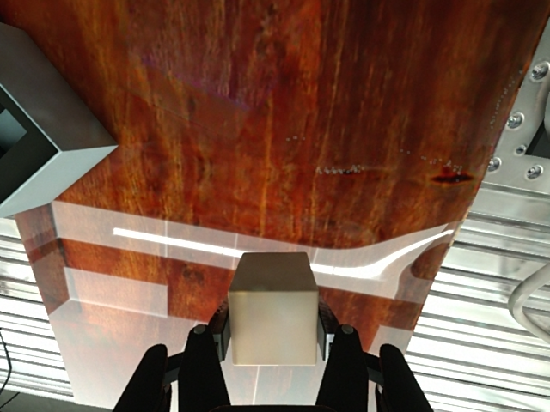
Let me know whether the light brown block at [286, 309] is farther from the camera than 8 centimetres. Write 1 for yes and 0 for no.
1
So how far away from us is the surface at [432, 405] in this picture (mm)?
399 millimetres
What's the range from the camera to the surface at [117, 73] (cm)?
25.3 centimetres
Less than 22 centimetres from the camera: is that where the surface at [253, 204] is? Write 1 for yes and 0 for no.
0
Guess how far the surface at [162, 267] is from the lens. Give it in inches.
13.3 inches
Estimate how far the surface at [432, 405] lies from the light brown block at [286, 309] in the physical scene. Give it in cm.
47.4 centimetres
